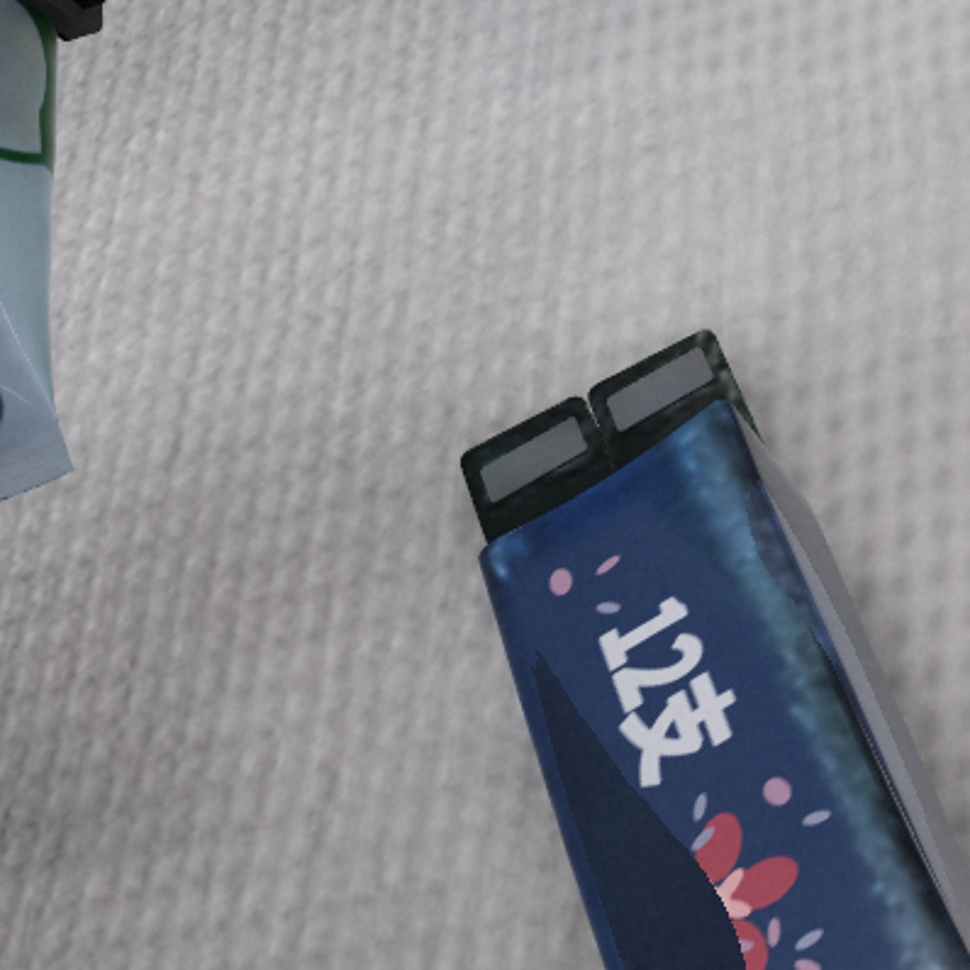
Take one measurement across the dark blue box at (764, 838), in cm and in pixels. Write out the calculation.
True size: about 6.7 cm
Edge pixels: (587, 914), (925, 769)
Size in pixels = sqrt((925 - 587)^2 + (914 - 769)^2) = 368 px
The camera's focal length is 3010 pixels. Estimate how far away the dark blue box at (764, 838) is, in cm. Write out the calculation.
Distance from the camera = focal length * true size / size in pixels = 3010 * 6.7 / 368 = 54.8 cm
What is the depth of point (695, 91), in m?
0.706
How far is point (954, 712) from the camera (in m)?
0.581
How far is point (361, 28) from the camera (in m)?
0.765
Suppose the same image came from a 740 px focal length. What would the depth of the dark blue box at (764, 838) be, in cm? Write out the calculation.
Distance from the camera = focal length * true size / size in pixels = 740 * 6.7 / 368 = 13.5 cm
